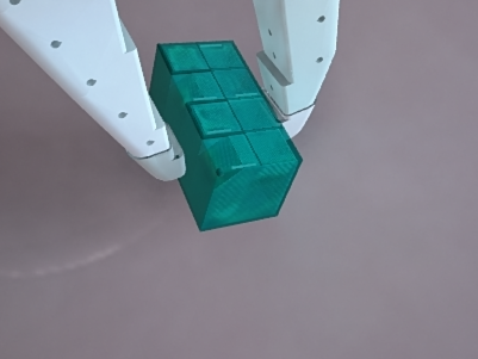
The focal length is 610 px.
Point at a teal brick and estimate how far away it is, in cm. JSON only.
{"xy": [242, 152], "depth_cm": 12.4}
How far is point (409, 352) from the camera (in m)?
0.130
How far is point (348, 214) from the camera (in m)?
0.150
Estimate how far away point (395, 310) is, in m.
0.135
